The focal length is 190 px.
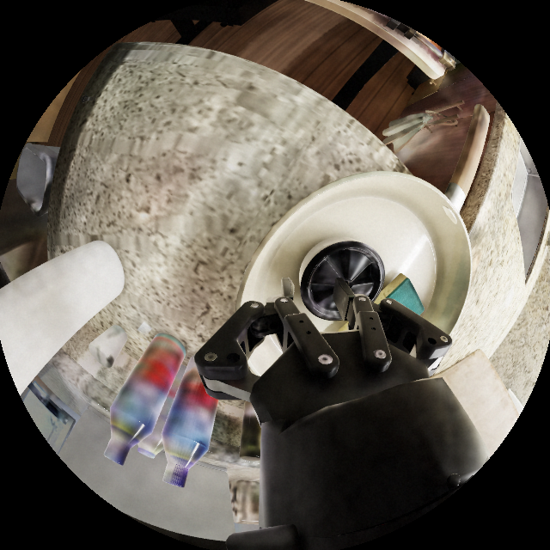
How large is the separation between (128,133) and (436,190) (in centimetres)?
33.1

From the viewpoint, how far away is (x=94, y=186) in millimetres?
160

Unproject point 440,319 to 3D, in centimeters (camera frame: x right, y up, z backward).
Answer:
(24.0, -6.4, -20.5)

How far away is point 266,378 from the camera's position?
0.07 metres

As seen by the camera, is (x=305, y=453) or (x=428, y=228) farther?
(x=428, y=228)

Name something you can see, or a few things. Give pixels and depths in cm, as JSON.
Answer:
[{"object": "bottle", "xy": [158, 375], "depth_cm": 18.1}]

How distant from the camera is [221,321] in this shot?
0.770 ft

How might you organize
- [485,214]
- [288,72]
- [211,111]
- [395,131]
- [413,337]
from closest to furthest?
[413,337]
[211,111]
[485,214]
[395,131]
[288,72]

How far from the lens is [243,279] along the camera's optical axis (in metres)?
0.15

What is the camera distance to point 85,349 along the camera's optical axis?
210 millimetres

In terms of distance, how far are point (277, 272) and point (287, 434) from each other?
171mm

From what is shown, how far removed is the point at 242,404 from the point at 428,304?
0.36m

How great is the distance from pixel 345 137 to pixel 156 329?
0.34 meters

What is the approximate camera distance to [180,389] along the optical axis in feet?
0.65

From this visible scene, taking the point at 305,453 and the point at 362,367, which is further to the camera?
the point at 362,367

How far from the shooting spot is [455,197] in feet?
0.41

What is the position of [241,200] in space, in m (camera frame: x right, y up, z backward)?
(-0.033, 0.073, -0.180)

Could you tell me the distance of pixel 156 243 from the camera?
19.5 cm
